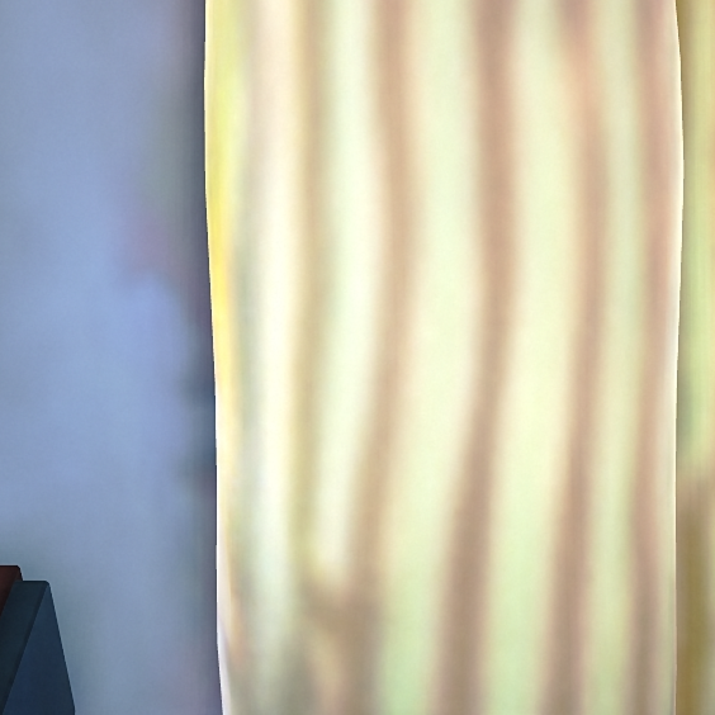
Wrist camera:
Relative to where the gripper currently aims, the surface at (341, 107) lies zero inches left and two inches up.
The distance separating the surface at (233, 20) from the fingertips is two inches.
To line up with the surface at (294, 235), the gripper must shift left.
